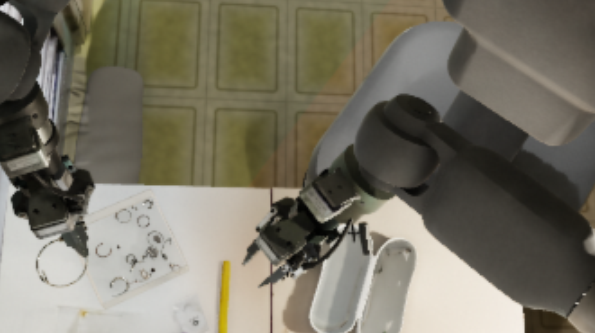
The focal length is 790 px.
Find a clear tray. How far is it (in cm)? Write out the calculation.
Location: (98, 265)
Edges: (108, 207), (147, 291)
Apparent size = √((147 − 108)² + (291 − 207)²) = 93 px
Physical size ≈ 12.8 cm
Distance = focal length × physical size ÷ apparent size = 790 × 12.8 ÷ 93 = 108.7 cm
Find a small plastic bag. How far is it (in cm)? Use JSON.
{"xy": [184, 310], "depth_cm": 107.0}
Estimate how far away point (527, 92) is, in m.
1.015
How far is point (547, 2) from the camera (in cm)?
82.6
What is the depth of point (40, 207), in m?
0.846
